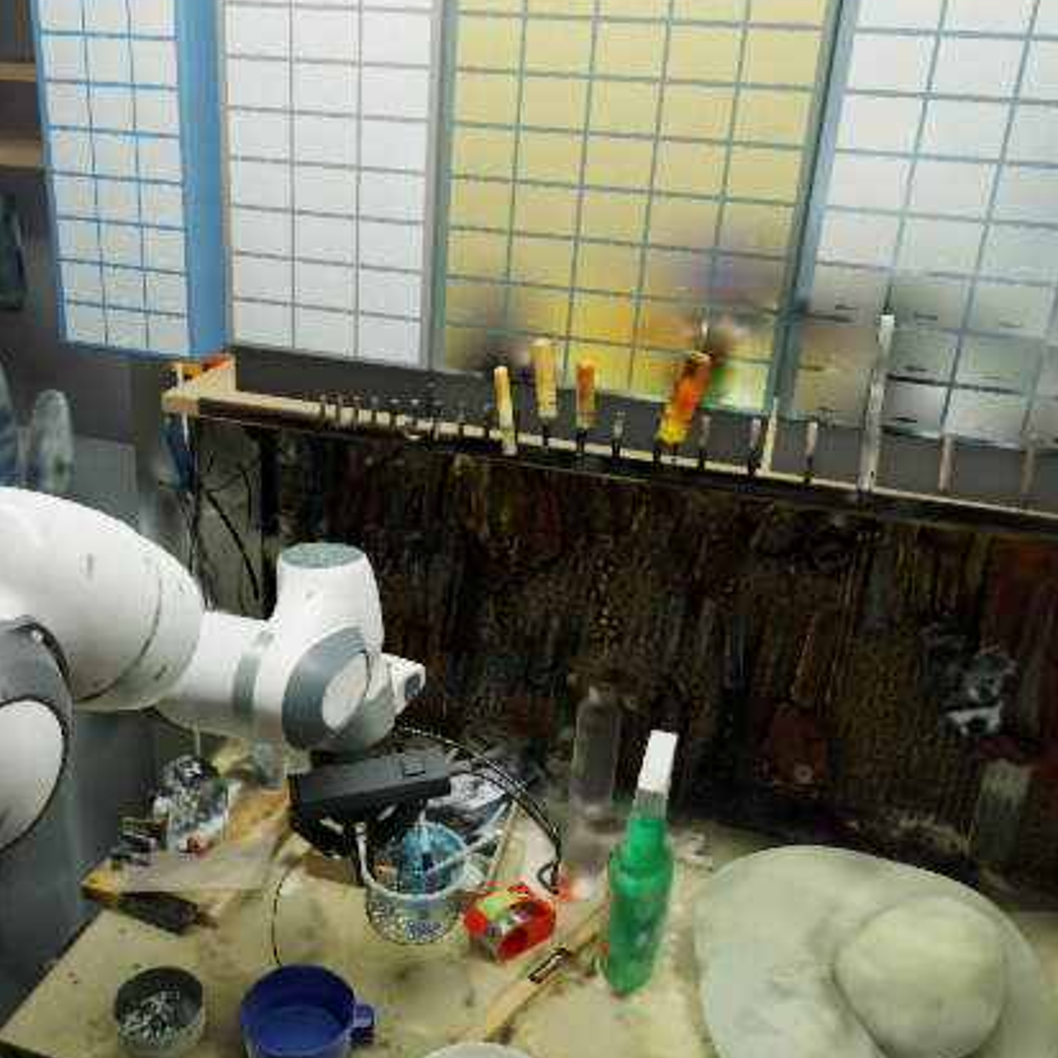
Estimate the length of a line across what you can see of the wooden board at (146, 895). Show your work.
True size ~ 16.3 cm
Edges: (84, 881), (227, 915)
Size in the image = sqrt((227 - 84)**2 + (915 - 881)**2) = 147 px
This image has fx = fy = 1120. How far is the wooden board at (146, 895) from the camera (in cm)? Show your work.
Distance from the camera = focal length * true size / size in the image = 1120 * 16.3 / 147 = 124.2 cm
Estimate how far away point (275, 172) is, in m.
1.065
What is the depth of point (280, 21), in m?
1.013
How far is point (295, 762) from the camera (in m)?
1.422
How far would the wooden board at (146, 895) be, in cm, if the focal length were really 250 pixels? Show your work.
Distance from the camera = focal length * true size / size in the image = 250 * 16.3 / 147 = 27.7 cm
